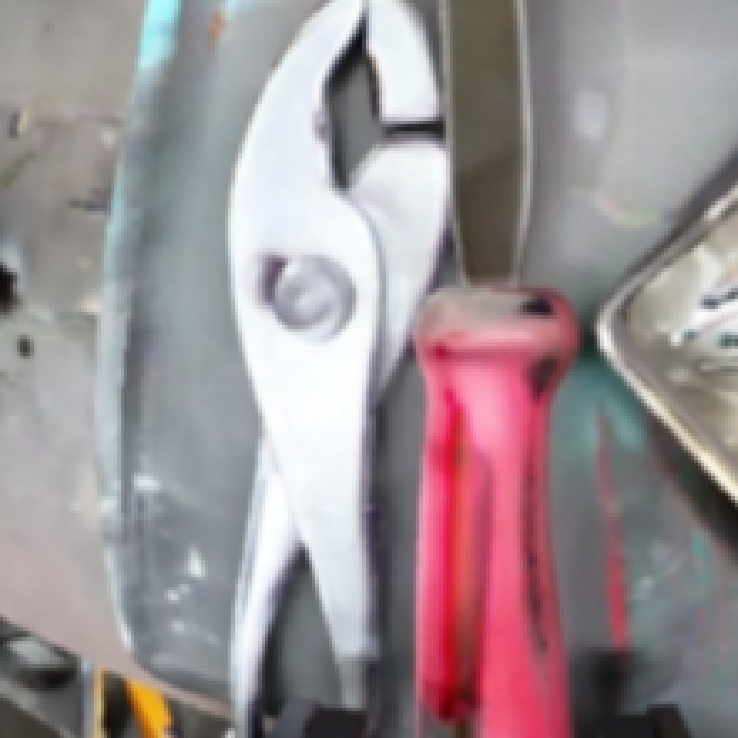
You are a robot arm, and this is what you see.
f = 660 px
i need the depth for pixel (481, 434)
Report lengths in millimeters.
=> 88
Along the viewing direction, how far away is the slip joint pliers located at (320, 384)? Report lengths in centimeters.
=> 10.6
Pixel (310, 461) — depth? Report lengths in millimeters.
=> 109
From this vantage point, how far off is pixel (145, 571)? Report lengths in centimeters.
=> 13.5
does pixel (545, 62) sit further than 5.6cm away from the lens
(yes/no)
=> yes
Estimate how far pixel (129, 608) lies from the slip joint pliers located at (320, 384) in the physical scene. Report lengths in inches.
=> 3.0
